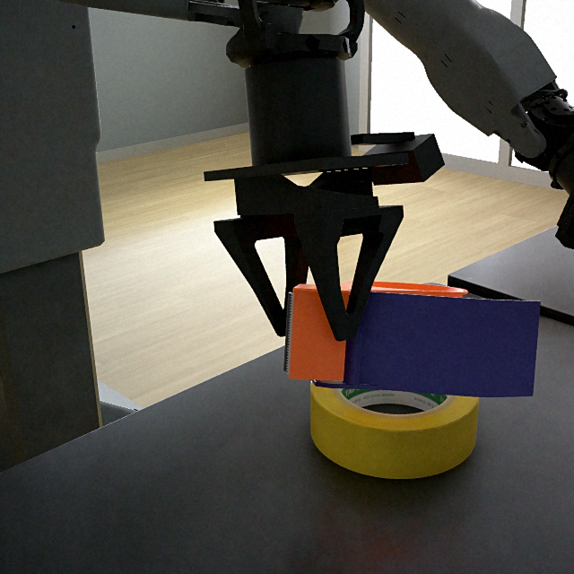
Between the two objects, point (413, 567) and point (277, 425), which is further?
point (277, 425)

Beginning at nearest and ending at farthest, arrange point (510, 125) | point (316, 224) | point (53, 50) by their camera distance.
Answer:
point (316, 224)
point (53, 50)
point (510, 125)

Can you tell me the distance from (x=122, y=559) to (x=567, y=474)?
0.289 meters

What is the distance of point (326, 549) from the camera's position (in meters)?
0.474

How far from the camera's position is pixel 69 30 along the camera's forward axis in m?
0.871

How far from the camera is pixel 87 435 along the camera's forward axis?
59.0 centimetres

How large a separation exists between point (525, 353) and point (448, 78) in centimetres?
55.8

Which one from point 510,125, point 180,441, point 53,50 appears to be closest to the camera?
point 180,441

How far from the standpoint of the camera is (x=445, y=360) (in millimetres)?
467

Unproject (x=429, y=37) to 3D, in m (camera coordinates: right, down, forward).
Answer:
(0.165, -0.290, 0.948)

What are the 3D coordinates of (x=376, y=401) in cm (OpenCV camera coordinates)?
(6.8, 8.7, 62.3)

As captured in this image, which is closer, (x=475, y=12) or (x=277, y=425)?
(x=277, y=425)

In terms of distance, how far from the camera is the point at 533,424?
59.4 cm

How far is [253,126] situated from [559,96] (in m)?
0.610

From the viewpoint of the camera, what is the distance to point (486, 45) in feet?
2.989

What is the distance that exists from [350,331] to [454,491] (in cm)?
14.3

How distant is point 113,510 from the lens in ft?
1.674

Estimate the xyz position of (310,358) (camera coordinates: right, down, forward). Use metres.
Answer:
(0.013, 0.040, 0.461)

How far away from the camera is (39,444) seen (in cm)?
100.5

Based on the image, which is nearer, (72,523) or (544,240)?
(72,523)

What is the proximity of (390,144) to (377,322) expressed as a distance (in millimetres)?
126

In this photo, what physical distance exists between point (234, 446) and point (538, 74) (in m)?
0.600

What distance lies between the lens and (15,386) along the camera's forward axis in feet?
3.151
